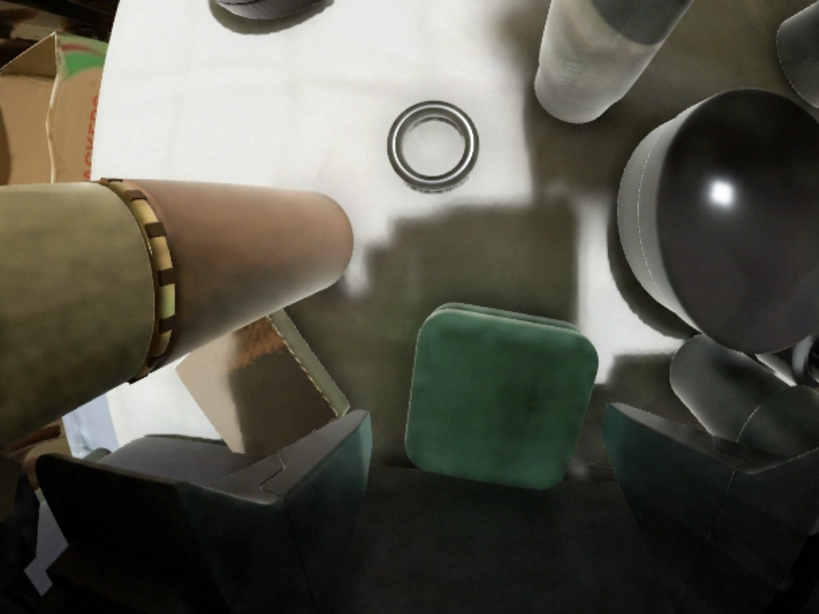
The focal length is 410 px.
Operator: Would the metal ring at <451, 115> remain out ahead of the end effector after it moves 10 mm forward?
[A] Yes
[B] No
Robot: [A]
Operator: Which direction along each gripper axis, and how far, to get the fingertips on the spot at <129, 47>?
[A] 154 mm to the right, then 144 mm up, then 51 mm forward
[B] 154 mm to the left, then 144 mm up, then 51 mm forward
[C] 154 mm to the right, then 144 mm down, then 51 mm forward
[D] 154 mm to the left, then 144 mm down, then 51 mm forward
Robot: [B]
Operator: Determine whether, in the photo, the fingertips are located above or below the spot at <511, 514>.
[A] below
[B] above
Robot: [B]
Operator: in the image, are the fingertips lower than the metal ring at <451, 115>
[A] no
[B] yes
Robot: [B]
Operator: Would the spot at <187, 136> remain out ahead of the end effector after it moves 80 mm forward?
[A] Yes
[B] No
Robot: [B]
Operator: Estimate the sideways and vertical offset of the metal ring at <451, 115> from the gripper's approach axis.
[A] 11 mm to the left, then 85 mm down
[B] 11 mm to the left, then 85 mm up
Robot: [B]
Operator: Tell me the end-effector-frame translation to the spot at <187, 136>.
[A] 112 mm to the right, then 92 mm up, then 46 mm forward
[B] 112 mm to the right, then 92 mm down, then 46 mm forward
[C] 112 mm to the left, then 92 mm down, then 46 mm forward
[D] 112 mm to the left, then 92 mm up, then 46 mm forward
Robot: [D]
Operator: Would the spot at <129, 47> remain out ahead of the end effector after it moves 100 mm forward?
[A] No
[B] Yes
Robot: [A]
